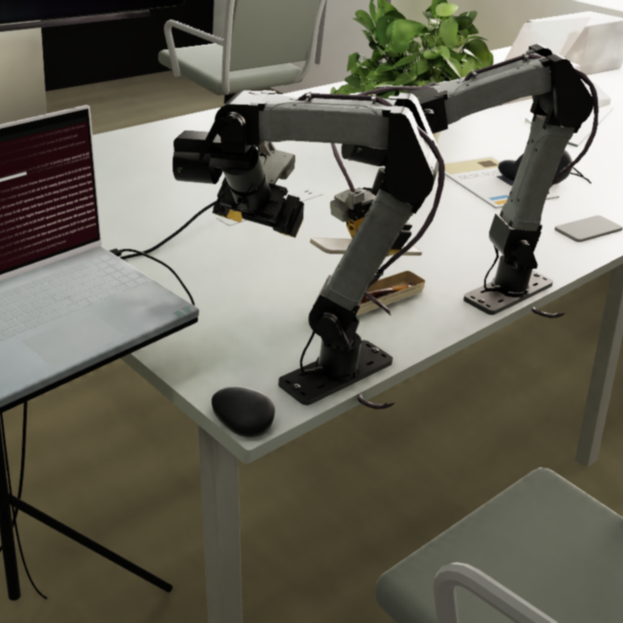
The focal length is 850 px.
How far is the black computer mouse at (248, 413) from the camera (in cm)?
130.2
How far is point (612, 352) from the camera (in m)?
2.17
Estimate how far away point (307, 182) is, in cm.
201.0
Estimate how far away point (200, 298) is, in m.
1.53
